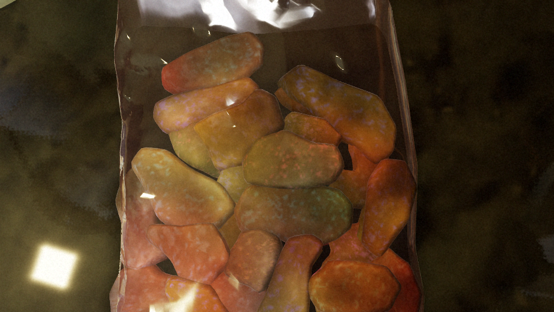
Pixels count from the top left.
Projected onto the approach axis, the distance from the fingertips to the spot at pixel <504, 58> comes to 6.2 cm.
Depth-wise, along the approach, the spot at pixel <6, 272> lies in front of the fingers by 2.8 cm.
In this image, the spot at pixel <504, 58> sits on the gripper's right.
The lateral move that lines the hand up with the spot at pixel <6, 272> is 7.3 cm to the left.
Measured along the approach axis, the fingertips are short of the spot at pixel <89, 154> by 4.7 cm.
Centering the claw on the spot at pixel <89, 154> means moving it 5.1 cm to the left and 1.8 cm up.
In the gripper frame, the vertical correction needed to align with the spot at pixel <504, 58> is 4.1 cm up.
